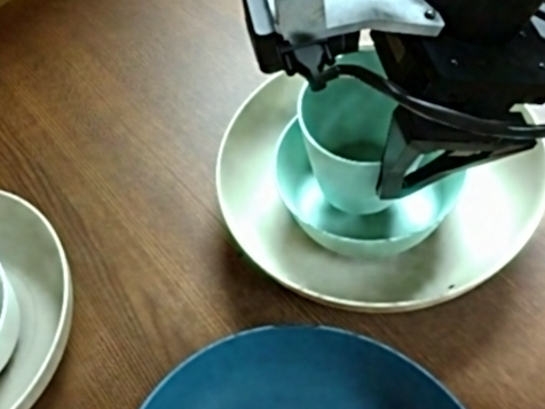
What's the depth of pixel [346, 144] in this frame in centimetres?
44.1 cm.

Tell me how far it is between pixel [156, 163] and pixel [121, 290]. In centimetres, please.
11.1 cm.

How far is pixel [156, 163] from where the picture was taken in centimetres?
49.4 cm.

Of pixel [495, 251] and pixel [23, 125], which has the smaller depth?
Pixel [495, 251].

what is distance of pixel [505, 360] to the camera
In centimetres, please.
39.0 cm.

